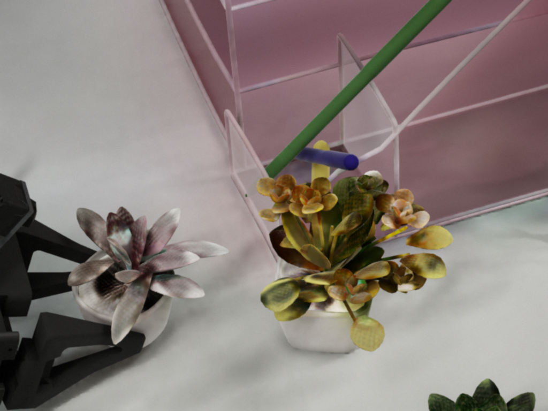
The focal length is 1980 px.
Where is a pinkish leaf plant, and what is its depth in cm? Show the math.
Position in the image: (123, 281)
Opposite edges: (84, 318), (178, 208)
Span in the image = √((178 - 84)² + (318 - 208)²) = 145 px
Actual span ≈ 8.9 cm
Distance from the camera = focal length × actual span / span in the image = 1980 × 8.9 / 145 = 121.5 cm
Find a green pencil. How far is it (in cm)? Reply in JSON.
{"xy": [387, 56], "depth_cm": 122.1}
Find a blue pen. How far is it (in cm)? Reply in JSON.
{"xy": [318, 157], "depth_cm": 126.5}
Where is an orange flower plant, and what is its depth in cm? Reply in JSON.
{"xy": [333, 278], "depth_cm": 114.2}
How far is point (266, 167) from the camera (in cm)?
129.8
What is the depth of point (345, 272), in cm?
114.4
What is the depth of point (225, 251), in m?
1.198
